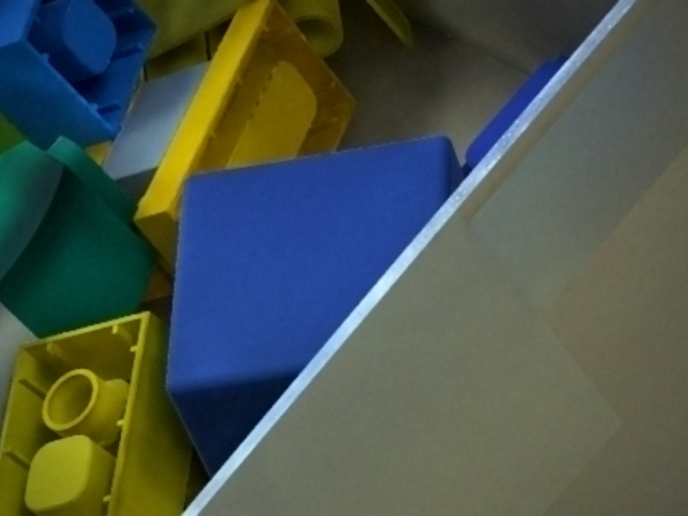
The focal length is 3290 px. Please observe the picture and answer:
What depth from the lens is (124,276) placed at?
0.643m

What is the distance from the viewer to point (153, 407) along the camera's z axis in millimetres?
607

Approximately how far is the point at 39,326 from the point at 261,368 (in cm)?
7.2

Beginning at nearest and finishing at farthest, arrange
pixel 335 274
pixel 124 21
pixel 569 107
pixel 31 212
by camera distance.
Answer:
pixel 569 107
pixel 335 274
pixel 31 212
pixel 124 21

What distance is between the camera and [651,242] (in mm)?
526

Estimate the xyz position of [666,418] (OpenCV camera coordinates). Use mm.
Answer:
(53, 26, 540)

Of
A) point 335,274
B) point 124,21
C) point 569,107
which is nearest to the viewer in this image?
point 569,107

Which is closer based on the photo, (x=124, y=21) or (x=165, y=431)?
(x=165, y=431)

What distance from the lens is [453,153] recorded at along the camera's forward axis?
59.9 cm

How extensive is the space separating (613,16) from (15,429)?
16.8cm

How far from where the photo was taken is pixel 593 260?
0.520 metres

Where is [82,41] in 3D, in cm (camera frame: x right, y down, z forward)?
(-5.3, -4.4, 67.2)

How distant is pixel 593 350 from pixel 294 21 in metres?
0.182

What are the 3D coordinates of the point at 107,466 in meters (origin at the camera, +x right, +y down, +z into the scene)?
(-0.044, 0.038, 0.605)

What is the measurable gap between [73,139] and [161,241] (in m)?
0.043

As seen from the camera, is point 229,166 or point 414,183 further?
point 229,166

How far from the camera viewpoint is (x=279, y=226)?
23.43 inches

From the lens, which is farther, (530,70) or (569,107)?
(530,70)

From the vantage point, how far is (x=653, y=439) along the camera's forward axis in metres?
0.540

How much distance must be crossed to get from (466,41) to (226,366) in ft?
0.445

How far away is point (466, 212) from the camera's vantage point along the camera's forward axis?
50.2 centimetres

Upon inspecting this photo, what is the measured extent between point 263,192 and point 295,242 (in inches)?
0.59

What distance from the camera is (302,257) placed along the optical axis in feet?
1.932
